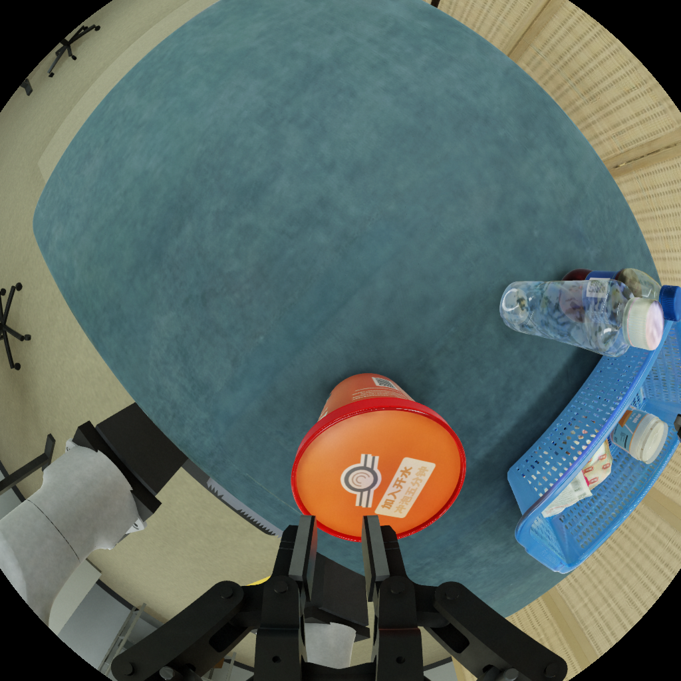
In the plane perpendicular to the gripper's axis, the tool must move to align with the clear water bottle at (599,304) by 0.168 meters to the right and 0.109 meters up.
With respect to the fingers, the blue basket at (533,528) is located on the right.
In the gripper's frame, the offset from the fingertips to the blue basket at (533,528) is 0.223 meters to the right, 0.144 meters down and 0.093 meters forward.
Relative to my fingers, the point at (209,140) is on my left.
